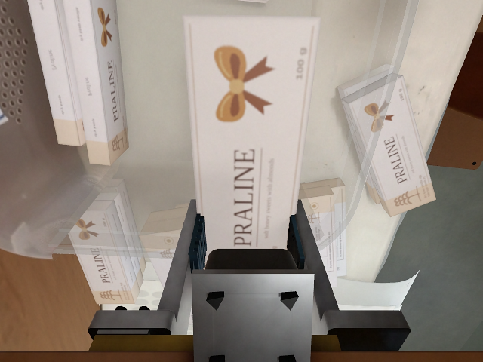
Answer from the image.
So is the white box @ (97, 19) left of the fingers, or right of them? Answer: Left!
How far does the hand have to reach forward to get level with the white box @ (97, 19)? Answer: 14.5 centimeters or so.
